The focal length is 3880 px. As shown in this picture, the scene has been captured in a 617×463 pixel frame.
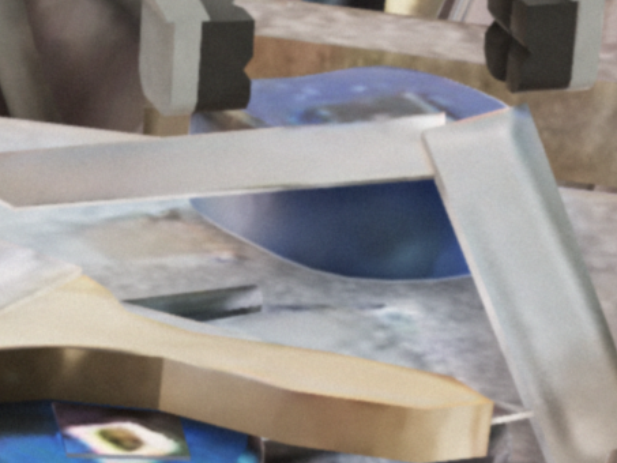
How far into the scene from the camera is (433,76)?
106.1cm

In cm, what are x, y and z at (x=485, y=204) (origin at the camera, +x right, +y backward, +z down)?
(4.5, -98.1, -0.7)

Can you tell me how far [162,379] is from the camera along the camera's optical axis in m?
0.858

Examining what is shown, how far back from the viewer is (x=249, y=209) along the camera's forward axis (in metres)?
1.025

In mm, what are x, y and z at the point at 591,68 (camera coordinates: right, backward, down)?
(49, -676, -28)

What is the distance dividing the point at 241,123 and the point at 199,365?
0.593 ft

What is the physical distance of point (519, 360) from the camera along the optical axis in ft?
3.053

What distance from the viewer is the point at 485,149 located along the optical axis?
3.282 feet

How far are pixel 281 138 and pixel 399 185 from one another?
0.109 ft

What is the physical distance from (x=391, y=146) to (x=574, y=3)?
0.335 metres

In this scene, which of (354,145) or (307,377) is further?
(354,145)

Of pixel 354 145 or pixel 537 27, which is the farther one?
pixel 354 145

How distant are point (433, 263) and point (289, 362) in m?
0.165

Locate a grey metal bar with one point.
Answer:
(508, 211)

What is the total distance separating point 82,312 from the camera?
0.884 meters

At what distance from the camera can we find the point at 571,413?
91.5cm

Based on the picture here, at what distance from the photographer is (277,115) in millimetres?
1025
